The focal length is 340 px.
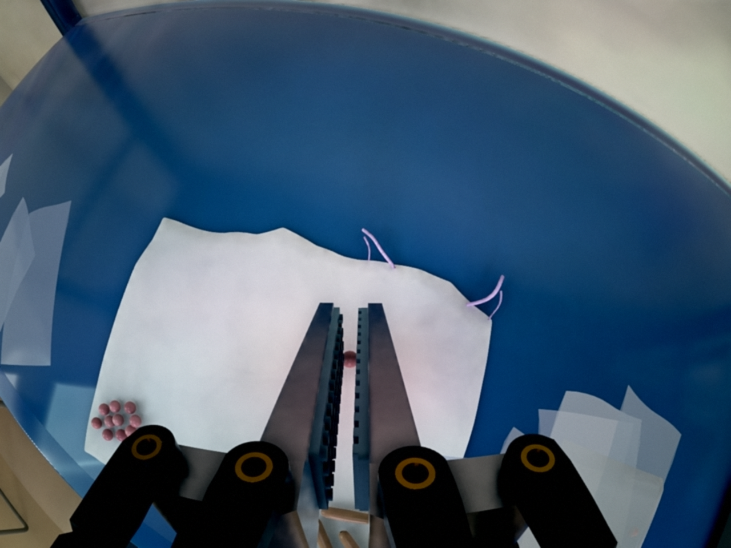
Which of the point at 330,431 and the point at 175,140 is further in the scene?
the point at 175,140

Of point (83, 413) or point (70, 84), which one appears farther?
point (70, 84)

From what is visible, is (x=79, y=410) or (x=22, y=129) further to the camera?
(x=22, y=129)

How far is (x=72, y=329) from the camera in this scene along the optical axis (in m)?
0.14

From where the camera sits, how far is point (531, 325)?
0.469 feet

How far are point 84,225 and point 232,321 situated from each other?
0.13m

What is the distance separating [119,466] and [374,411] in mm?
49

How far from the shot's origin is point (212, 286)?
147 millimetres

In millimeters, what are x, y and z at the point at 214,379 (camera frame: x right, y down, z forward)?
(-66, 46, 133)

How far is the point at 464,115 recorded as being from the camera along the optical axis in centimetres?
18.3

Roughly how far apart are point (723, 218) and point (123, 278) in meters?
0.43

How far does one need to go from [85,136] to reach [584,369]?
14.43 inches

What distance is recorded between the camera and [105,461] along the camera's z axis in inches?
4.64

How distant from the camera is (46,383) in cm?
12.9

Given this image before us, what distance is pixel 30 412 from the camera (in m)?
0.12

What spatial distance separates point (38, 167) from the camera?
18.1cm

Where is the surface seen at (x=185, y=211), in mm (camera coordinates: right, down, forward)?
(-97, -34, 162)
